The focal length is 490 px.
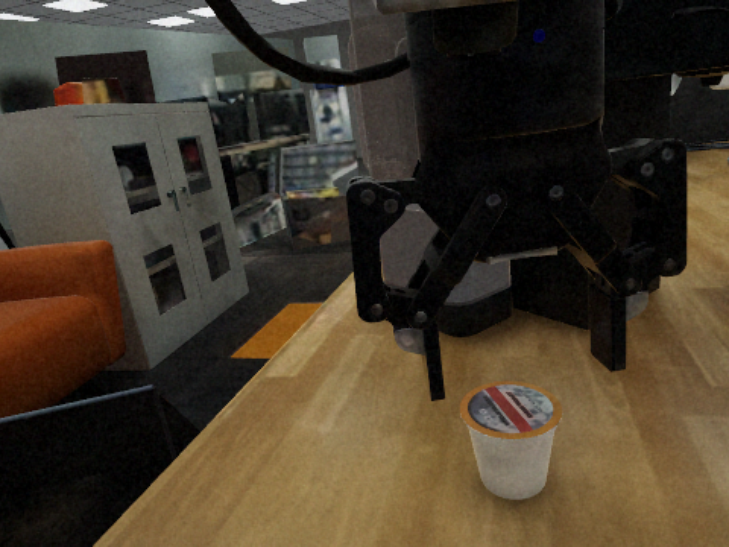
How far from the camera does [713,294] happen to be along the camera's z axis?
438mm

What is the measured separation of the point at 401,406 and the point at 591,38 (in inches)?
9.90

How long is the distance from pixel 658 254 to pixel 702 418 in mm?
140

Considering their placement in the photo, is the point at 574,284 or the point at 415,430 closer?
the point at 415,430

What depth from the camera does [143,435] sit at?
1.328 metres

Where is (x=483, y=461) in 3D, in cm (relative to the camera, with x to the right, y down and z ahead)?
(6.0, 9.5, 24.5)

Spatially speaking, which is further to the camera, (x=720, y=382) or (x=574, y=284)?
(x=574, y=284)

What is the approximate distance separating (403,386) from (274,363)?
4.91 inches

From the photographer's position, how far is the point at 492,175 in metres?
0.198

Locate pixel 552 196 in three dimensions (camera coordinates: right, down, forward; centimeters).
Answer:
(7.6, -3.1, 19.4)

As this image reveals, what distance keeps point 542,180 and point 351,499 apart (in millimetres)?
190

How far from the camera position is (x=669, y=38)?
29.1cm

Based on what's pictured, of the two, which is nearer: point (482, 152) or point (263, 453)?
point (482, 152)

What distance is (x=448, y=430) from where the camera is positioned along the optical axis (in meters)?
0.308

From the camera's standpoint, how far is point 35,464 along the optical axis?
4.310 feet

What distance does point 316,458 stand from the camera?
30.2 cm

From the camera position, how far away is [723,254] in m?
0.528

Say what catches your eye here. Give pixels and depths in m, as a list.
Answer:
- black cable coil [705, 146]: 1.206 m
